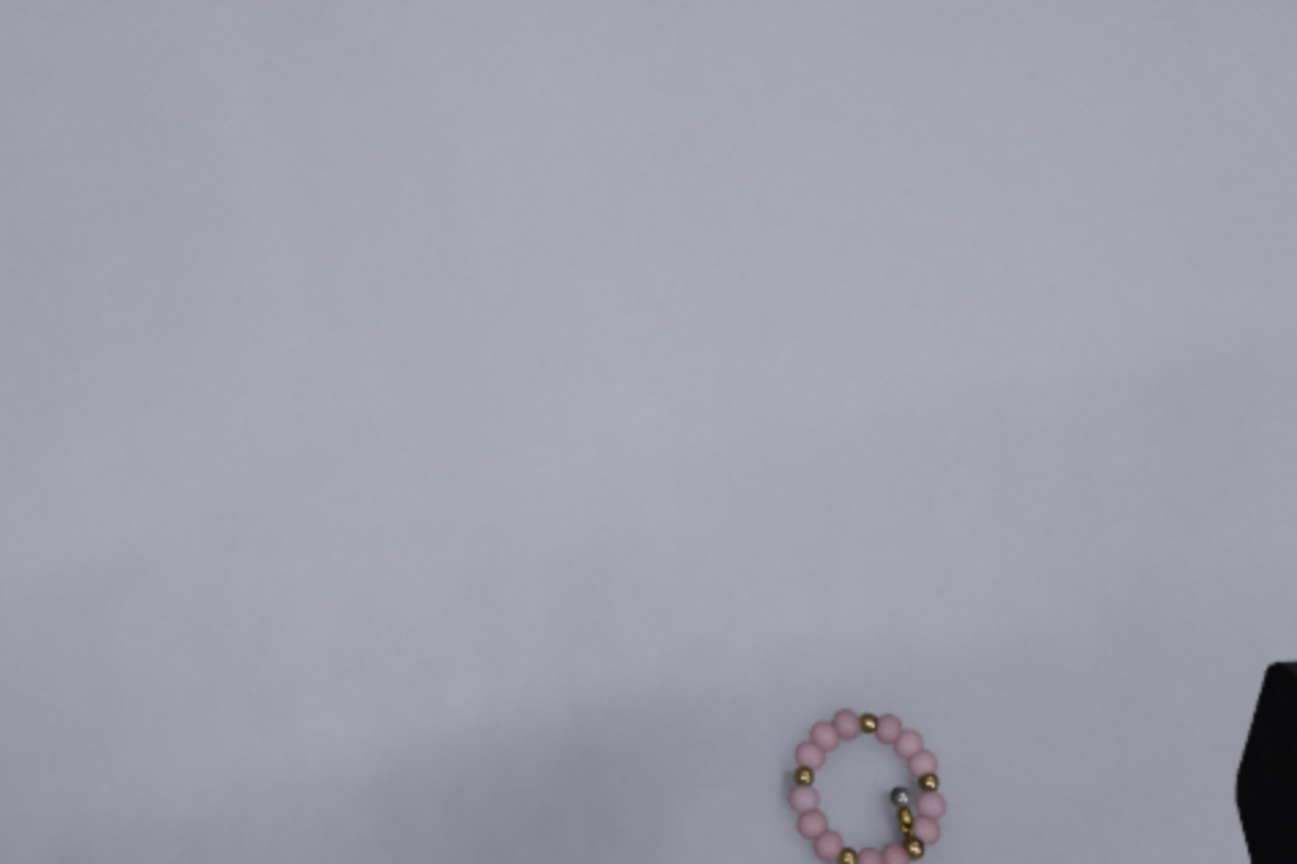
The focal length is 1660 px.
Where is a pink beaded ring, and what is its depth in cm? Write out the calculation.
Pixel: (813, 821)
Opposite edges: (795, 783), (945, 808)
Apparent size = √((945 − 795)² + (808 − 783)²) = 152 px
True size ≈ 2.4 cm
Distance from the camera = focal length × true size / apparent size = 1660 × 2.4 / 152 = 26.2 cm
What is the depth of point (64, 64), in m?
0.313
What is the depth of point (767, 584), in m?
0.285
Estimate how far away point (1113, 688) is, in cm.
28.5
